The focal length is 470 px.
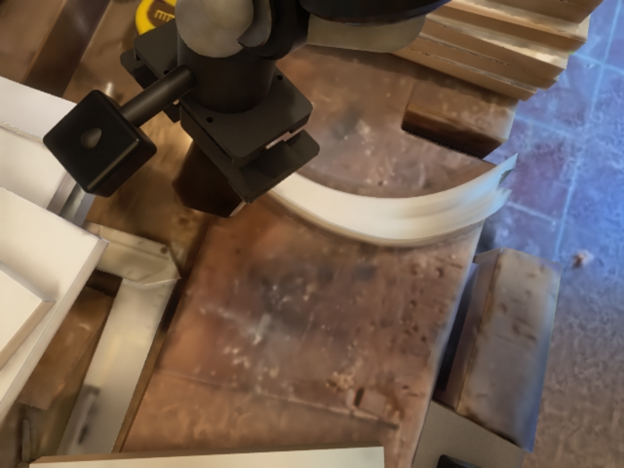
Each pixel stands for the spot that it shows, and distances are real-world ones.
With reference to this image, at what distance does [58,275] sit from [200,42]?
0.16 meters

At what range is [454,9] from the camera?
1.232 feet

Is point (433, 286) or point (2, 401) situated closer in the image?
point (2, 401)

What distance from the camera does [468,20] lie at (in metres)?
0.39

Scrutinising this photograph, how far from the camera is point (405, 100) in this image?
1.443 feet

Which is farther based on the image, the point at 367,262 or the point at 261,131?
the point at 367,262

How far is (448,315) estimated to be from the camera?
408 mm

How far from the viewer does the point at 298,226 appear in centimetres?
41.1

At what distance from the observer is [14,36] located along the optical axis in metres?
0.42

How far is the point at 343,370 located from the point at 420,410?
72 millimetres

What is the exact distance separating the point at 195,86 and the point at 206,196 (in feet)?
0.46

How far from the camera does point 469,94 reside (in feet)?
1.46

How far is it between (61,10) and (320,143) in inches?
10.38

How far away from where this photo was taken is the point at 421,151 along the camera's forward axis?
43.2 cm

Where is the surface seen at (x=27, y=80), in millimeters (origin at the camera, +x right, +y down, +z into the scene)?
(-250, -135, 418)

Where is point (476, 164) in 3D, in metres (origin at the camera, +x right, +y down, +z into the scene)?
(0.150, -0.064, 0.434)

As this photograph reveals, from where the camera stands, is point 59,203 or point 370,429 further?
point 370,429
